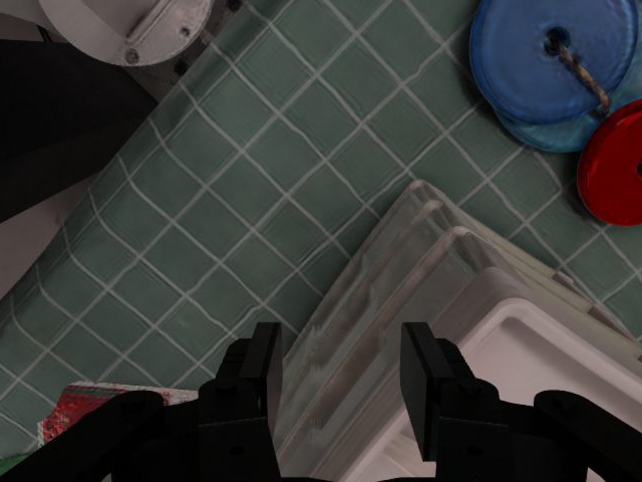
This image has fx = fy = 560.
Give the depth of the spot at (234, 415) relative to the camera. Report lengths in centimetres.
11.1 cm.
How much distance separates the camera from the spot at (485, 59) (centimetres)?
36.6 cm.
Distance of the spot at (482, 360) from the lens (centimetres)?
25.2 cm.
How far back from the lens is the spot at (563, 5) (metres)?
0.356 m.
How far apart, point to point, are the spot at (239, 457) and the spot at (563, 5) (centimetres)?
36.5 cm.
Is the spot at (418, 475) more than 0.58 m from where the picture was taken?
Nope.
